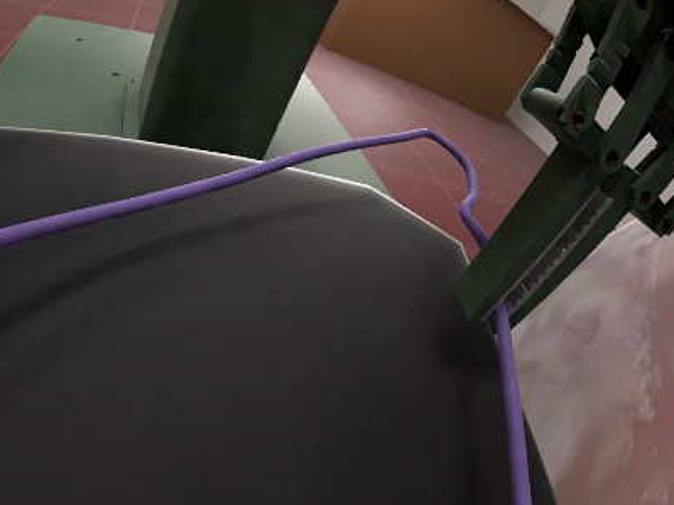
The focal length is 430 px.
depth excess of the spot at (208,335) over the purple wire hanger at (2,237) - 47 millimeters
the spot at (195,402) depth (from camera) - 113 millimeters
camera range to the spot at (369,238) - 220 millimeters
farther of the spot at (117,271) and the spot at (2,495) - The spot at (117,271)
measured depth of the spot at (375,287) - 192 millimeters
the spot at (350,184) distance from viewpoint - 259 millimeters
